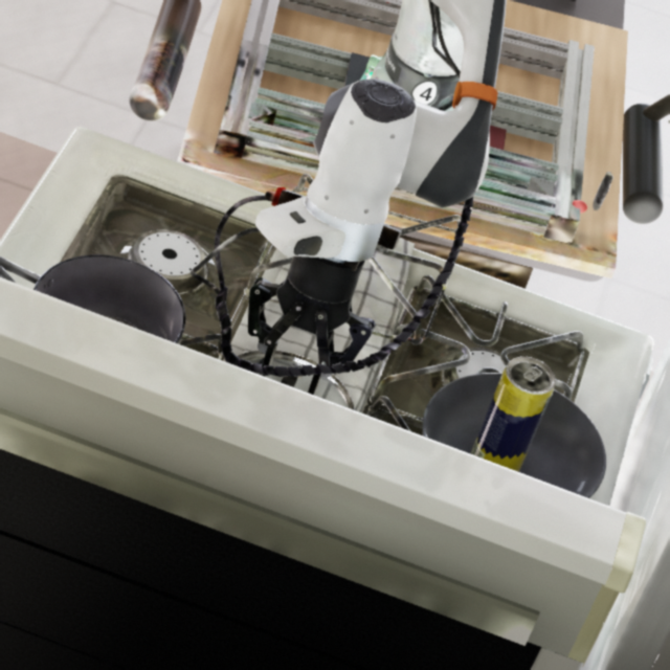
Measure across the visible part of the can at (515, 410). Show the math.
Physical span ≈ 5.7 cm
Edge pixels: (491, 401), (541, 421)
Span in the image = √((541 − 491)² + (421 − 401)²) = 54 px
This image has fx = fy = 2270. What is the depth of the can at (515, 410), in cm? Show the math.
Distance from the camera = focal length × physical span / span in the image = 2270 × 5.7 / 54 = 239.6 cm
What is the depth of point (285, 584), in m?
2.288
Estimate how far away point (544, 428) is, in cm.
253.6
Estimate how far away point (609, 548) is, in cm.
210.9
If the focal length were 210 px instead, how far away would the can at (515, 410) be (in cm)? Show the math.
Distance from the camera = focal length × physical span / span in the image = 210 × 5.7 / 54 = 22.2 cm
